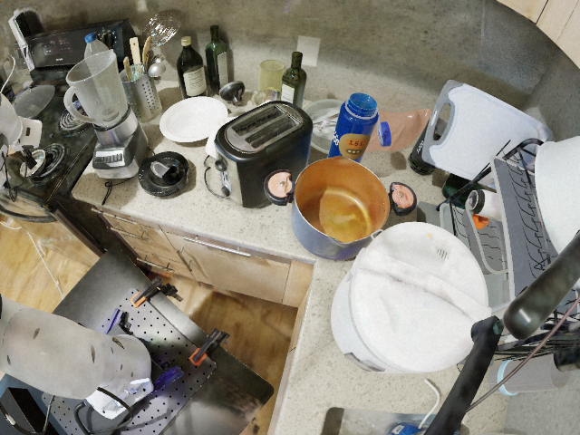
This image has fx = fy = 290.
Input: Estimate depth: the white rice cooker at pixel (408, 270). Report lengths in centimetres.
Output: 41.2 centimetres
Input: Of the tall green oil bottle at pixel (219, 66) and the blender jar at pixel (95, 93), which lies nearer to the camera?
Output: the blender jar
Input: what depth is pixel (536, 142) at
Report lengths in centimetres.
Output: 47.0 centimetres
Input: Pick the farther one: the blue water bottle at pixel (360, 105) or the copper lined pot at pixel (326, 214).
Output: the copper lined pot
